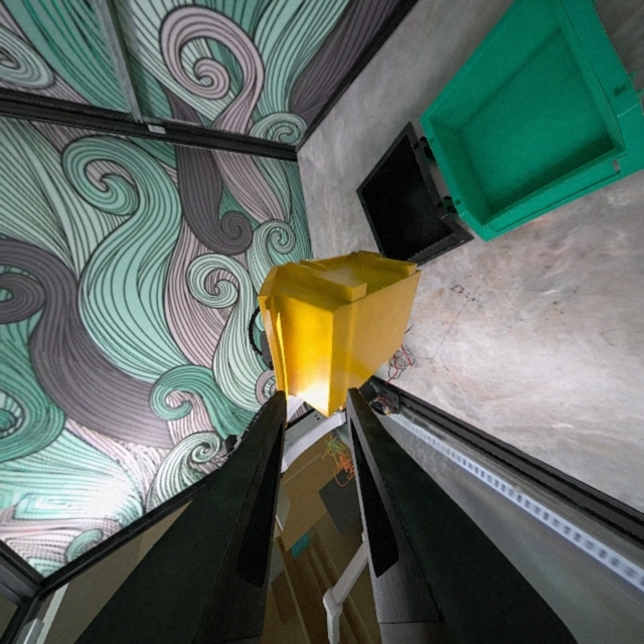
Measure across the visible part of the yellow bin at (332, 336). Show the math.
Physical span ~ 16.6 cm
Opposite edges: (307, 402), (348, 253)
Span in the image = sqrt((348 - 307)**2 + (402 - 253)**2) = 155 px
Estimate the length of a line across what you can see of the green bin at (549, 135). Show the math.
Physical span ~ 18.4 cm
Opposite edges: (493, 27), (573, 200)
Span in the image = sqrt((573 - 493)**2 + (200 - 27)**2) = 191 px
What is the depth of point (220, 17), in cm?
29.1
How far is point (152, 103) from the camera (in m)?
0.40
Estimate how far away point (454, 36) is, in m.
0.25
